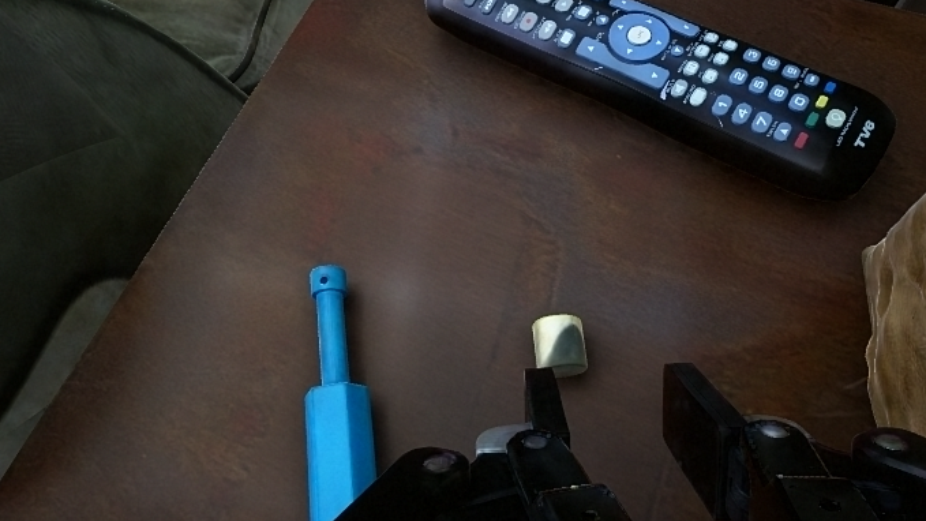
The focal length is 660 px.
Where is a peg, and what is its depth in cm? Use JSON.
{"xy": [558, 351], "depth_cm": 23.7}
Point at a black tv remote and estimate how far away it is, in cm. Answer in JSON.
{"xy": [809, 115], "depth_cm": 25.6}
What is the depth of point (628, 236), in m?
0.273
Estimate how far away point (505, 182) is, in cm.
28.7
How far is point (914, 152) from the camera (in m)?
0.278
